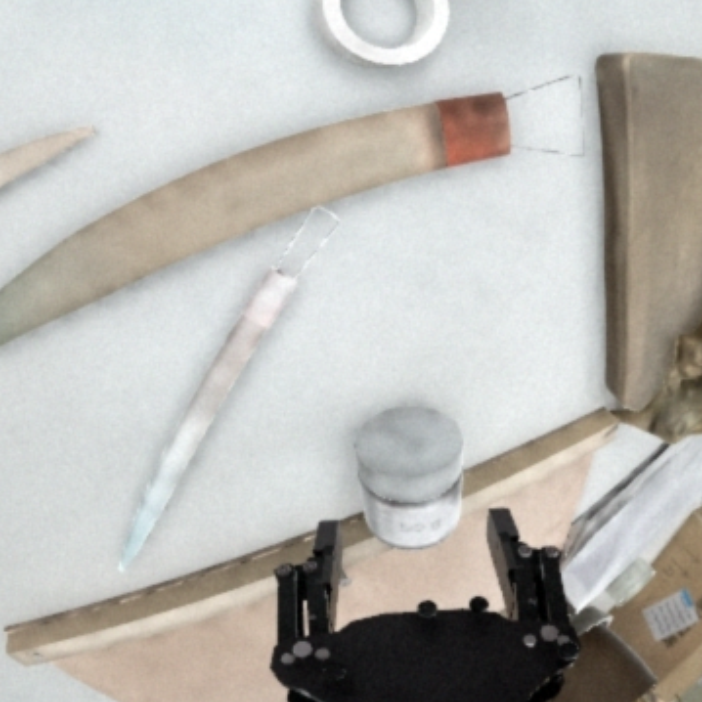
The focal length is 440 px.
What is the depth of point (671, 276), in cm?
22.8
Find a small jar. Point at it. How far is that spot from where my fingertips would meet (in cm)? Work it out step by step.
Where the fingertips would meet: at (414, 528), depth ≈ 17.9 cm
Small jar: at (427, 521), depth ≈ 19.8 cm
Forward = object depth - fingertip depth = 19.8 - 17.9 = 1.9 cm
Right of the fingertips ≈ 0.7 cm
Down from the fingertips ≈ 0.2 cm
Distance = √(forward² + right² + down²) = √(1.9² + 0.7² + 0.2²) = 2.0 cm
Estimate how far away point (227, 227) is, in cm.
13.1
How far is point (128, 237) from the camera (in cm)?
11.6
